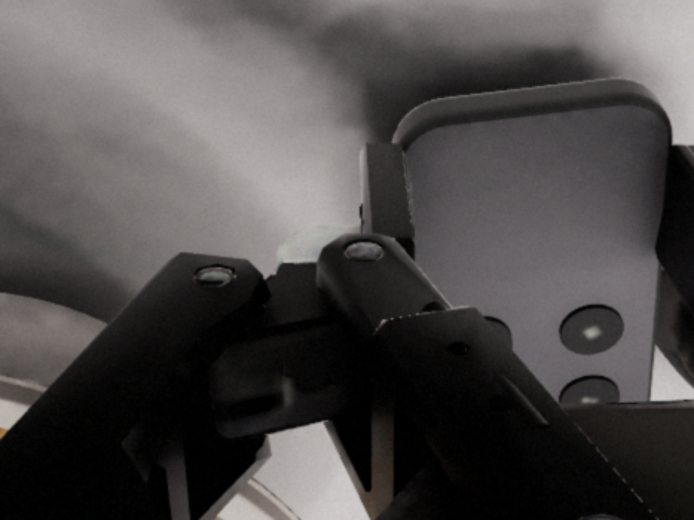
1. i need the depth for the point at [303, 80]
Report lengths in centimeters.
17.7
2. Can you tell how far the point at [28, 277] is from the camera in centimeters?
20.5
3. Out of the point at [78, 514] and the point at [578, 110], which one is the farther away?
point at [578, 110]
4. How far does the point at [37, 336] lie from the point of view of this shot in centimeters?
17.6
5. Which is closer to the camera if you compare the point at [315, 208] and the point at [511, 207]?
point at [511, 207]
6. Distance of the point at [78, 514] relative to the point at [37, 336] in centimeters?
9.8
